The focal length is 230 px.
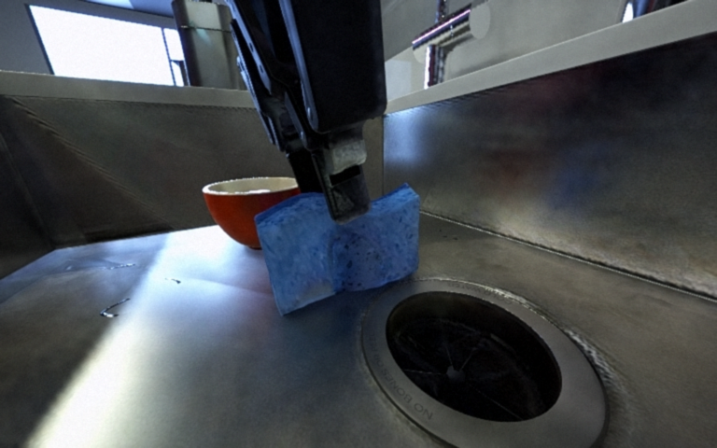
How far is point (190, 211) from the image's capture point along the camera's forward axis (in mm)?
286

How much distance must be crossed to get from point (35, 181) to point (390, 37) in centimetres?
57.8

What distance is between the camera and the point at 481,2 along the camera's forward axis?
254 millimetres

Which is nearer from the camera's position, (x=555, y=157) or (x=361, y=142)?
(x=361, y=142)

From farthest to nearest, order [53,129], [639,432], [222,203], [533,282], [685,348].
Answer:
[53,129], [222,203], [533,282], [685,348], [639,432]

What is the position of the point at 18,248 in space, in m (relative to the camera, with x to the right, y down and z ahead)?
(-0.301, 0.022, 0.201)

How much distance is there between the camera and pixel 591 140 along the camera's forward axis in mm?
168

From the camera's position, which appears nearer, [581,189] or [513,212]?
[581,189]

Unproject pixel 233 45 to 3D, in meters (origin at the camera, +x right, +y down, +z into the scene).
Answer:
(-0.266, -0.382, 0.485)

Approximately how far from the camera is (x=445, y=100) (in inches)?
10.61

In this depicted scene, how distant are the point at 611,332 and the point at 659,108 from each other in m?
0.139

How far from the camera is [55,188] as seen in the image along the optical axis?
22.8 cm

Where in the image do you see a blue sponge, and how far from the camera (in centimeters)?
[325,267], 14.7 centimeters

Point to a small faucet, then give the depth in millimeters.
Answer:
[434, 44], 298 millimeters

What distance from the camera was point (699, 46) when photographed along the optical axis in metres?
0.124

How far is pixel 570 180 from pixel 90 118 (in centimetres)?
44.5

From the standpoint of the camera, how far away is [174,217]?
28.0 centimetres

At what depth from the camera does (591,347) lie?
0.119 metres

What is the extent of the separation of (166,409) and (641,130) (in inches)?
11.76
